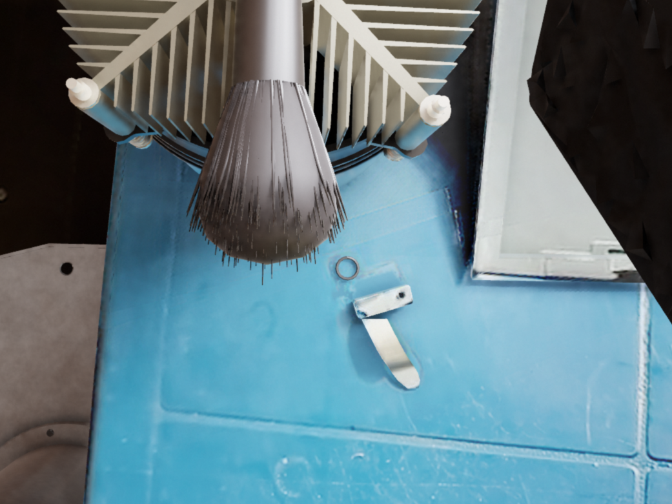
The separation between the fingertips and the small silver metal clip near (409, 376) measures two hundred thirty-two millimetres.
The off-center distance of the brush near (284, 197) from the gripper centerline is four millimetres to the right.
Depth-wise, along the approach, the brush near (284, 197) lies in front of the fingers by thirty millimetres.
The TCP, moving up or down in the tool frame to center on the brush near (284, 197), needs to go forty-five millimetres down.
